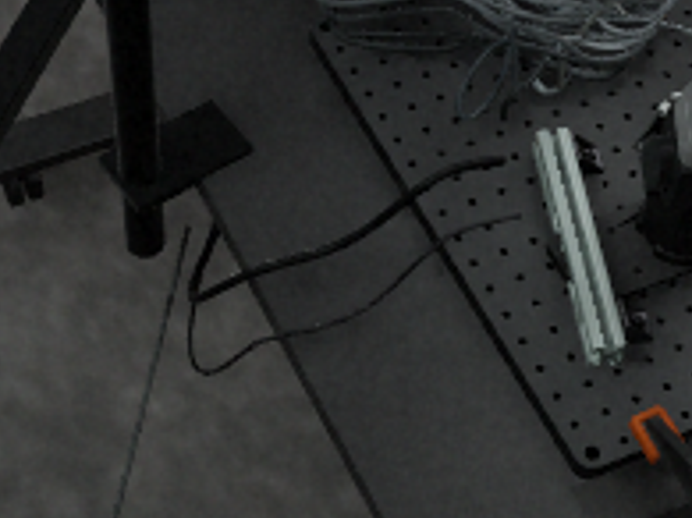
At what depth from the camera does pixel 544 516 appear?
1.32 m

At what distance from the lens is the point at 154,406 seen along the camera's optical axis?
2.30 metres

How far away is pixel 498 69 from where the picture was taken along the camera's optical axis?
153.8 centimetres

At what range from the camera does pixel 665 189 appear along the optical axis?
1351 mm

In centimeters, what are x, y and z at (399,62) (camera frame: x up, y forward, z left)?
(15.6, 153.6, -4.2)

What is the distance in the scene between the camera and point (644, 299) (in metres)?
1.42

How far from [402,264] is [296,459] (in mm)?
859

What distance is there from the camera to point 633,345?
4.565 ft

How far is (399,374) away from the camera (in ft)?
4.54

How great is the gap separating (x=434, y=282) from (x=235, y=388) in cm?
91.6

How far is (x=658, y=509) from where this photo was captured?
1.33 m

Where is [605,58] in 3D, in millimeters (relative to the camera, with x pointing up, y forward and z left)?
(156, 1510, -203)

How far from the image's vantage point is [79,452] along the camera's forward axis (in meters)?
2.26

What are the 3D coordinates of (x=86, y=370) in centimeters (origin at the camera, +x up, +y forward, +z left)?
(-13.5, 232.3, 31.3)
